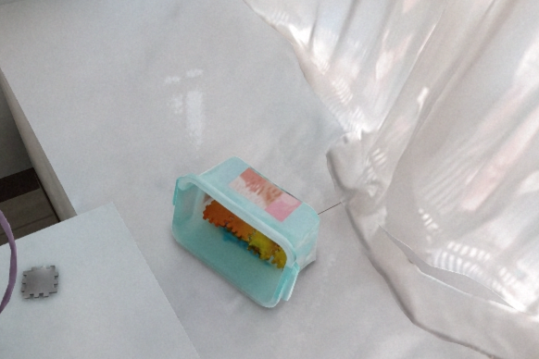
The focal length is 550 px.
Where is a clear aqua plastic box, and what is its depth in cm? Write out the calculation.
Location: (277, 215)
Endpoints: (176, 180), (303, 268)
Span in pixels = sqrt((303 - 176)^2 + (268 - 180)^2) = 155 px
Real span: about 27.5 cm
Distance = focal length * real span / span in pixels = 550 * 27.5 / 155 = 97.6 cm
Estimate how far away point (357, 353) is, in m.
0.963
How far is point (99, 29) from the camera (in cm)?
130.1
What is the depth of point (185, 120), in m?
1.191
